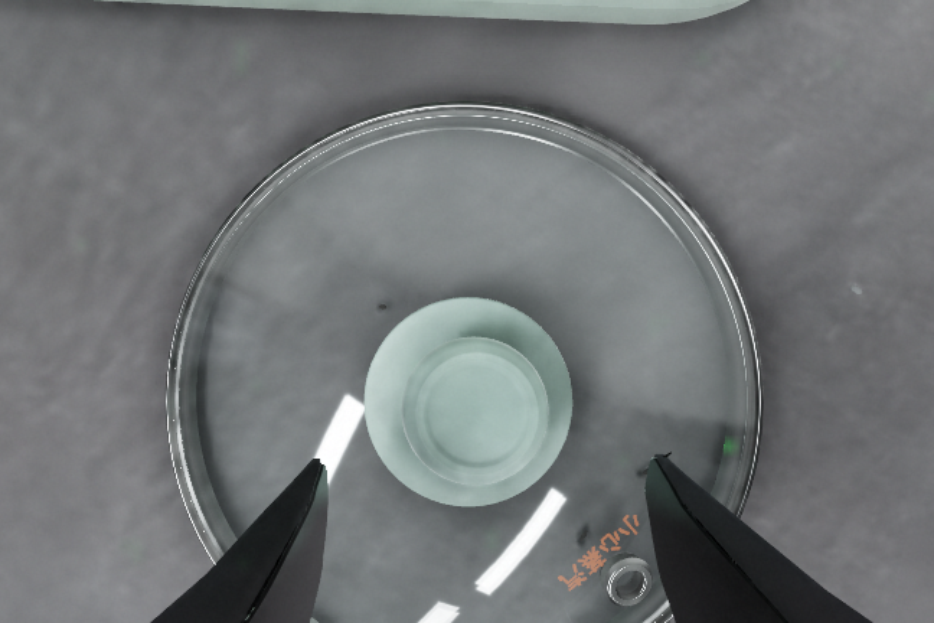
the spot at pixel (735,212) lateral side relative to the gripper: Right.
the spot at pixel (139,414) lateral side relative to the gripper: Left.
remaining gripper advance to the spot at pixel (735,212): 8 centimeters.
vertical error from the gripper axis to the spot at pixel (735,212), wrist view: 3 centimeters up.
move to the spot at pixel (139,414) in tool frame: 9 centimeters left; 2 centimeters down; 5 centimeters forward.
